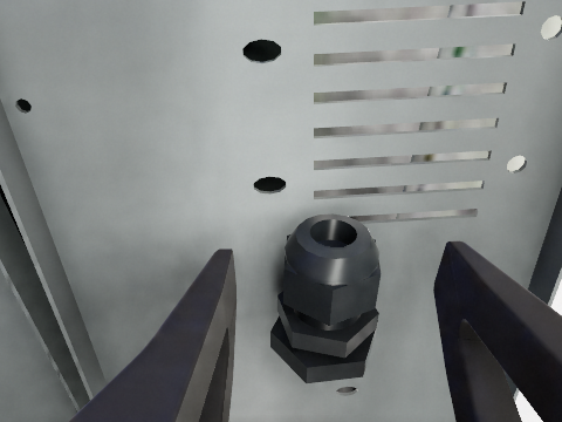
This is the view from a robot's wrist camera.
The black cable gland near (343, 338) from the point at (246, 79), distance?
5.2cm
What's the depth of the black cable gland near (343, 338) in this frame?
9.4cm
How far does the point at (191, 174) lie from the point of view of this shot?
9.7cm
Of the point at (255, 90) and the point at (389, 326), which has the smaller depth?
The point at (255, 90)
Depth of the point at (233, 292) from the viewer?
9.6cm
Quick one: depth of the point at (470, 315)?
8.0cm
